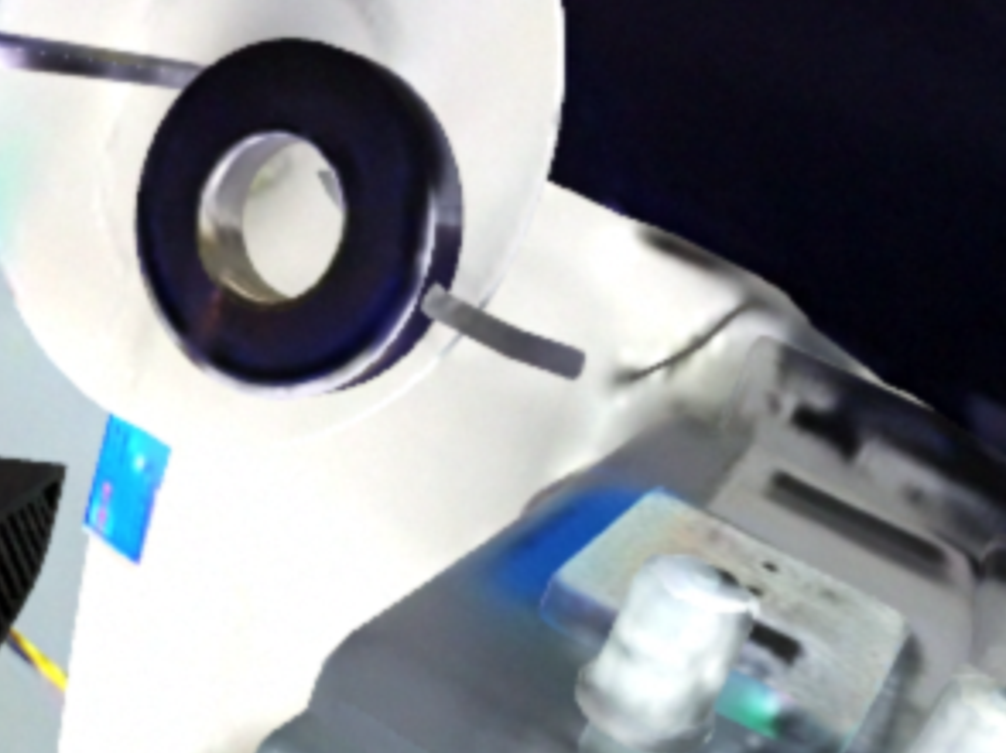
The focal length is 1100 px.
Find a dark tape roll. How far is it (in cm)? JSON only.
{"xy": [388, 142], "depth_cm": 24.3}
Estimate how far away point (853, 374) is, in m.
0.316
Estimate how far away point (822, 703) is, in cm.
17.9
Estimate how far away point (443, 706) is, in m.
0.165
